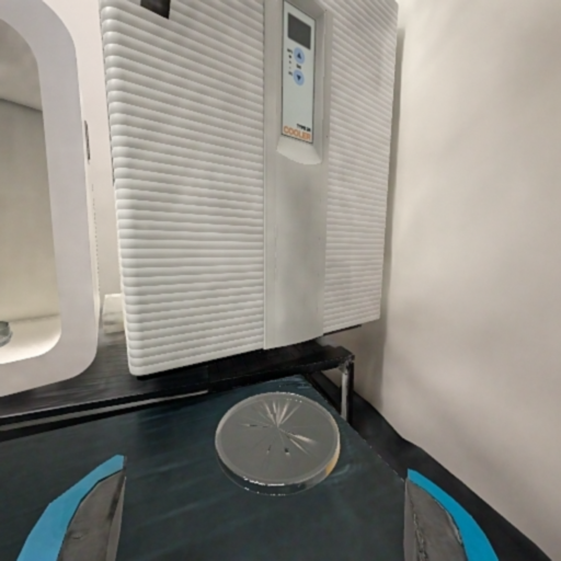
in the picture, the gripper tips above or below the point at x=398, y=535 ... Above
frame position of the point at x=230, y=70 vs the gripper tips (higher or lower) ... Higher
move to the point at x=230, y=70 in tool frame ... Left 3.9 cm, up 27.2 cm, forward 11.3 cm
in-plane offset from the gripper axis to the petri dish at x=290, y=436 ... Right 1.2 cm, down 3.0 cm
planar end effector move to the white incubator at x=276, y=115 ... Right 0.1 cm, up 24.8 cm
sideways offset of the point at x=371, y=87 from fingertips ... Right 12.1 cm
